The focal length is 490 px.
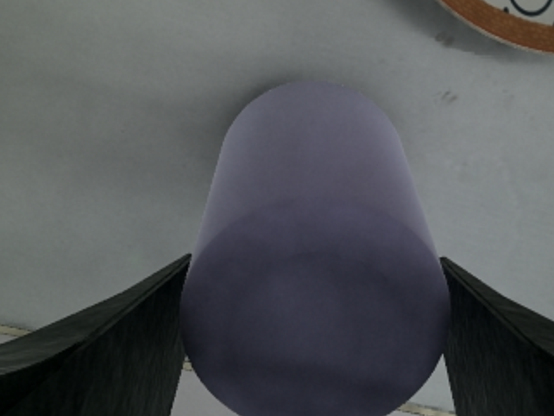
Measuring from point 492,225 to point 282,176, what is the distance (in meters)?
0.18

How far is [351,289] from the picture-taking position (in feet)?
0.34

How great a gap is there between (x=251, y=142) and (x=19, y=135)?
149mm

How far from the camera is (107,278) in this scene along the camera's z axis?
0.28 m

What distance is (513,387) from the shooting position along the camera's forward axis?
85 millimetres

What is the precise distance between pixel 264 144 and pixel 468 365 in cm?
8.1

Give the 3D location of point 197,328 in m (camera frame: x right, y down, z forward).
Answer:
(-0.017, 0.026, 0.110)

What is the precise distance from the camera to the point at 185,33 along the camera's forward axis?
22.6cm

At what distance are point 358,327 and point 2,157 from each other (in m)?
0.21

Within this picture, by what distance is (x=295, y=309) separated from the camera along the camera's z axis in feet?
0.35

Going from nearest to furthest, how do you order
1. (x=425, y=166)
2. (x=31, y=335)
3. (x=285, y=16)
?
(x=31, y=335)
(x=285, y=16)
(x=425, y=166)

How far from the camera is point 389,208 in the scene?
106 millimetres

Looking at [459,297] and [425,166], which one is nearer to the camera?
[459,297]

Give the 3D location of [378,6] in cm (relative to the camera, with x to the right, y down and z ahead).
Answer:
(4.6, -9.1, 21.5)

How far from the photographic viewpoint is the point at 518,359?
83 millimetres

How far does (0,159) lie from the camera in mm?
255

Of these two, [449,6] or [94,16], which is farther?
[94,16]
